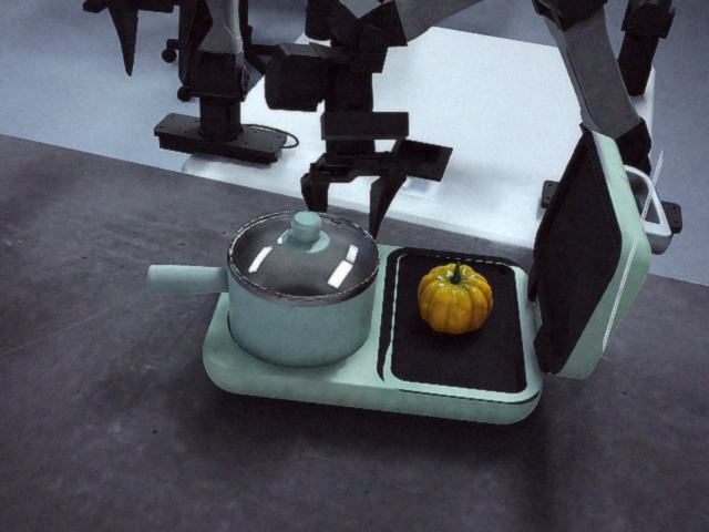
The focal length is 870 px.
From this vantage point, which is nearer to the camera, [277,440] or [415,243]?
[277,440]

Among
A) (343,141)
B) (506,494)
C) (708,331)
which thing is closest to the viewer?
(506,494)

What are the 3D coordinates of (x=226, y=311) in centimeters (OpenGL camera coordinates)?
(-14.1, -5.1, -95.3)

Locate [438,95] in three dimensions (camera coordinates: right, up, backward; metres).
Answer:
(0.150, 0.305, -1.553)

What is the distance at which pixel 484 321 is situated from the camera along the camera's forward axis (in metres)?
0.99

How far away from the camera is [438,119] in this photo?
4.865ft

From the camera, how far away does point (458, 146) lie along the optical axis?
4.630 feet

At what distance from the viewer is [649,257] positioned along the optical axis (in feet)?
2.54

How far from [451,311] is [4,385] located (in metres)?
0.48

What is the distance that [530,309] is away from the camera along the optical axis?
99.7cm

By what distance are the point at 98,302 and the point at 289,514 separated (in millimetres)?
387

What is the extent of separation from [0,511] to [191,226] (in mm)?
494

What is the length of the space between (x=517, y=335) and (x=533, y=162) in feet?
1.63

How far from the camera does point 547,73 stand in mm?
1655

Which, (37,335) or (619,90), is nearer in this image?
(37,335)

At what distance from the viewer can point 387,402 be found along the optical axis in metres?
0.88

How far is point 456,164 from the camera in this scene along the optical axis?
136.6cm

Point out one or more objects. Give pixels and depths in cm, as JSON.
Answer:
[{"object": "small green pot", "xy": [287, 339], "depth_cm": 86.8}, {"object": "clear lid", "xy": [320, 241], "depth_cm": 88.4}, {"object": "yellow pumpkin", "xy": [442, 296], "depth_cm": 93.4}]
